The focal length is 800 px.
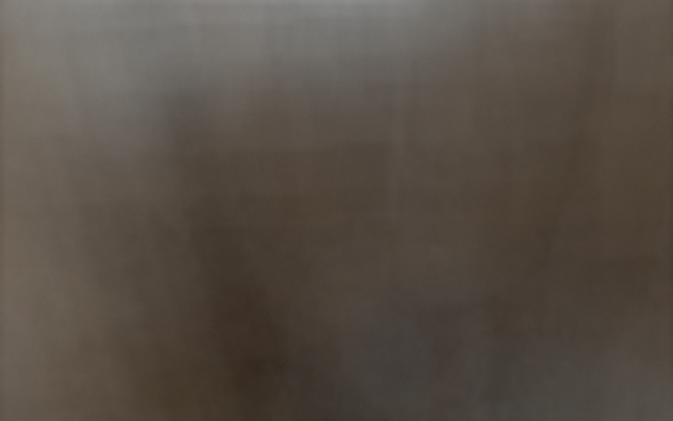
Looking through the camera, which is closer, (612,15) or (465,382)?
(612,15)

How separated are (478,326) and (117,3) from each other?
5.8 cm

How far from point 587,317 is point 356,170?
3.7 cm

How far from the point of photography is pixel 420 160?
9.0 cm

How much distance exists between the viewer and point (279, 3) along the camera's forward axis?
8.1cm

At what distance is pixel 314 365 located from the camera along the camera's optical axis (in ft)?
0.346

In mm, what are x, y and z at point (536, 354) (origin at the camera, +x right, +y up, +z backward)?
(26, -19, -105)

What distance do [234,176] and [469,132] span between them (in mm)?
27

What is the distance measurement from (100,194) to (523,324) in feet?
0.179

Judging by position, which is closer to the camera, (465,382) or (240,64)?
(240,64)

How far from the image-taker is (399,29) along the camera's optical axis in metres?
0.082

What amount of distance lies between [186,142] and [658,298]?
0.201ft

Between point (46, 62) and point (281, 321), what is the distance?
0.042 m

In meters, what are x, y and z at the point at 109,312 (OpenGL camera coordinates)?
(-0.028, -0.013, -0.100)

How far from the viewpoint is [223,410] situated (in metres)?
0.109

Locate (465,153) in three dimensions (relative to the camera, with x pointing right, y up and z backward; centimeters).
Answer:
(1.5, 0.6, -9.0)

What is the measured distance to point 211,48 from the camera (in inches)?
3.27

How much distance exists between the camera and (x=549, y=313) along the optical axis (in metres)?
0.102

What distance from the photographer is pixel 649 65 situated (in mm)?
85

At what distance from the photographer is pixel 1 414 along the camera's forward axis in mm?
109

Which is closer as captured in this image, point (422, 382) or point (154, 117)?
point (154, 117)
